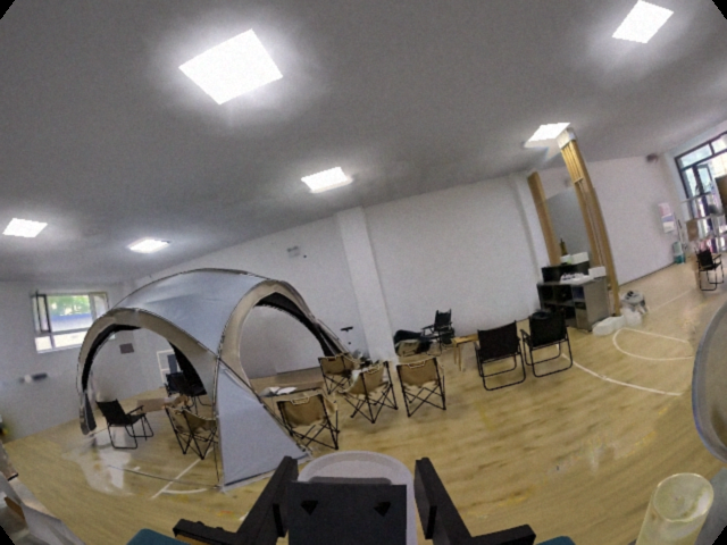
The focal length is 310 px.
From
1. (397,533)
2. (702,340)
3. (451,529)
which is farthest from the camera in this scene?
(702,340)

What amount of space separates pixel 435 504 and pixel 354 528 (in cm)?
6.7

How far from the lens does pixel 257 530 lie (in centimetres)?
7.8

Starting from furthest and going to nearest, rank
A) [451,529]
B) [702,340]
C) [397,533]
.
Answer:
[702,340], [451,529], [397,533]

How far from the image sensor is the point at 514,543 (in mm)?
62

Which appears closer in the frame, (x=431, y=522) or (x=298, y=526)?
(x=298, y=526)

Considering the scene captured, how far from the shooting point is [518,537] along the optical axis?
63 millimetres

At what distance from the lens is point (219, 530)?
68mm

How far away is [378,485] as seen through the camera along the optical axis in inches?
2.23

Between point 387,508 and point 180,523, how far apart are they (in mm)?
77

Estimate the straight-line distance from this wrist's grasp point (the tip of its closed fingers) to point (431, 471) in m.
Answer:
0.041

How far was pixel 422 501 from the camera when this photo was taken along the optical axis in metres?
0.112

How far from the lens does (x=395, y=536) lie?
5.0cm

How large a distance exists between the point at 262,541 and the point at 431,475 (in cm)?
8.1

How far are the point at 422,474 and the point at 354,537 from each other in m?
0.086

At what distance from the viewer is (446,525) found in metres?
0.083

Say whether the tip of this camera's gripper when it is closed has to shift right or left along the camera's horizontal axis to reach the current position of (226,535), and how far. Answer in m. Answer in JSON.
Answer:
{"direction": "left", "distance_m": 0.041}

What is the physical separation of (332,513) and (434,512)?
72 millimetres

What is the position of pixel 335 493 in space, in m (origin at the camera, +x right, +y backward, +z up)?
(-0.006, -0.056, -0.049)

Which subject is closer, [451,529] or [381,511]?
[381,511]

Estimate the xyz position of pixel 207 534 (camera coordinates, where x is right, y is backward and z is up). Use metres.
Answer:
(-0.051, -0.064, -0.086)

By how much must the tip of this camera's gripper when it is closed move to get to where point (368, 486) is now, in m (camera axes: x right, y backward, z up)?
(0.005, 0.080, 0.061)

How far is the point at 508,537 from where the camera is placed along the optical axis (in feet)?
0.210

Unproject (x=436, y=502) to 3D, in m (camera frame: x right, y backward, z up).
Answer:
(0.030, -0.098, -0.095)

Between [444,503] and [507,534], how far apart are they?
0.035 meters

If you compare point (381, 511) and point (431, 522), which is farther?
point (431, 522)
